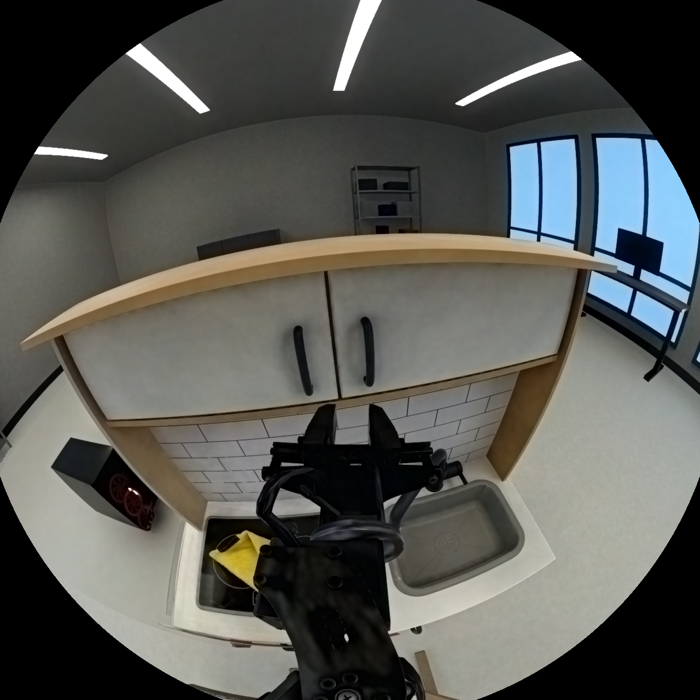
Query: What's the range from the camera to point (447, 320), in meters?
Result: I'd say 0.215 meters.
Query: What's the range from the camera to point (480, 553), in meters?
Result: I'd say 0.330 meters.
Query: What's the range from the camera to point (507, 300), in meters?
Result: I'd say 0.215 meters.
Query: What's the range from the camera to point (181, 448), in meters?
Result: I'd say 0.324 meters.
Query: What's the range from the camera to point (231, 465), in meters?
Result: I'd say 0.355 meters.
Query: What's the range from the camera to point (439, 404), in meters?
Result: I'd say 0.355 meters.
